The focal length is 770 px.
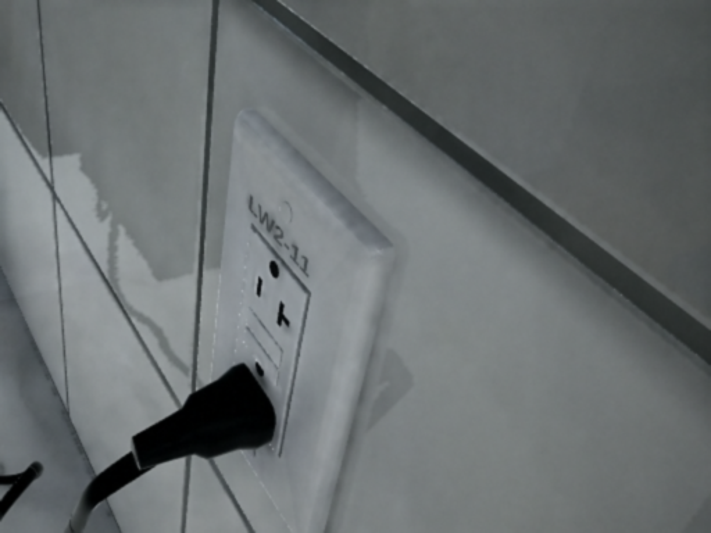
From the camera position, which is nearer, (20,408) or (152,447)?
(152,447)

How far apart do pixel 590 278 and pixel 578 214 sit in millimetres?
11

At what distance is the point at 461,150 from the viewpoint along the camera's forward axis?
0.154 meters

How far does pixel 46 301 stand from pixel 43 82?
191 millimetres

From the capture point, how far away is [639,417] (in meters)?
0.130

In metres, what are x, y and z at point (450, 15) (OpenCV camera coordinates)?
(0.018, -0.048, 0.147)

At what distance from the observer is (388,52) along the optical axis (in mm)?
165

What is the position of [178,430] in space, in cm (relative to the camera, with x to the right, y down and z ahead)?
(-5.3, 4.9, 23.1)

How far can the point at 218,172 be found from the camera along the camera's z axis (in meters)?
0.255

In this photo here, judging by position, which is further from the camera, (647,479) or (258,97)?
(258,97)

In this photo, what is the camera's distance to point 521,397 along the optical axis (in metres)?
0.154

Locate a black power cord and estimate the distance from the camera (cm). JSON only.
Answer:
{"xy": [115, 475], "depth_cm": 23.1}

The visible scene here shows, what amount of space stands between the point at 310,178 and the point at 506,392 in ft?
0.247

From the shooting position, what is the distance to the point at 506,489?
16.5 cm

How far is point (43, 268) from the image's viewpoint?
54.0 cm

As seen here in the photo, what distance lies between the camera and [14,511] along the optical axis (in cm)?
51.6

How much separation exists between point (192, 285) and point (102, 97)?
0.346ft

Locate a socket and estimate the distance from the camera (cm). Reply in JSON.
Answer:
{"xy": [277, 222], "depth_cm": 21.0}

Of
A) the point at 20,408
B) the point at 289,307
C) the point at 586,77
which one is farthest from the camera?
the point at 20,408
